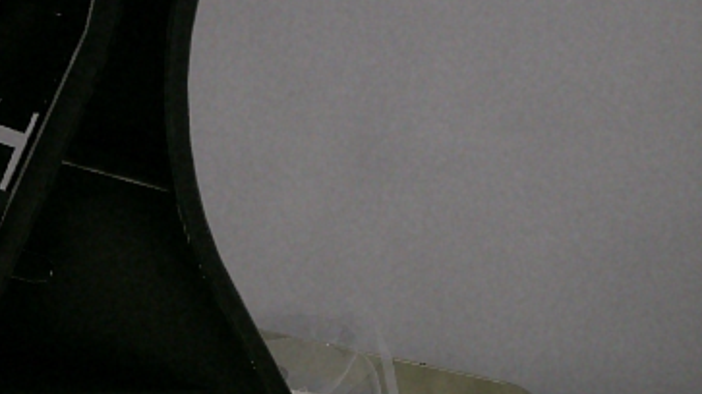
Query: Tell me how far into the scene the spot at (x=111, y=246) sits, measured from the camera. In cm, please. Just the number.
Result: 14
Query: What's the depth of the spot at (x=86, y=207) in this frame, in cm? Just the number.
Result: 13
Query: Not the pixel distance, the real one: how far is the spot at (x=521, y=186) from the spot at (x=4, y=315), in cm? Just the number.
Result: 49
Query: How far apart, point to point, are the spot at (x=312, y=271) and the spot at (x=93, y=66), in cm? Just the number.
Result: 55
